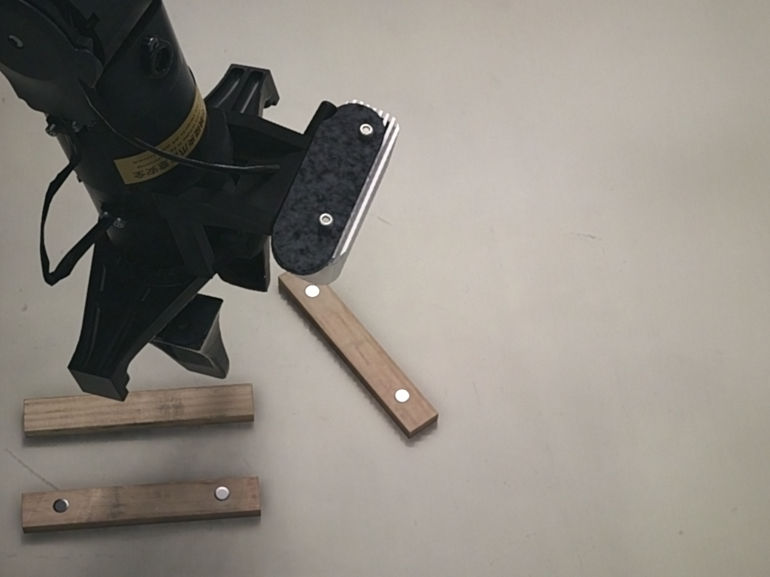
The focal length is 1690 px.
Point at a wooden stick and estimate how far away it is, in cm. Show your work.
Position in the image: (406, 411)
Endpoints: (342, 360), (372, 336)
Size in the image = √((372 − 342)² + (360 − 336)²) = 38 px
Physical size ≈ 1.9 cm
Distance = focal length × physical size / size in the image = 1690 × 1.9 / 38 = 84.5 cm
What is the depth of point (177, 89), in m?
0.628
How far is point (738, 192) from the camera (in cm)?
90.3
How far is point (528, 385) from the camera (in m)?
0.833
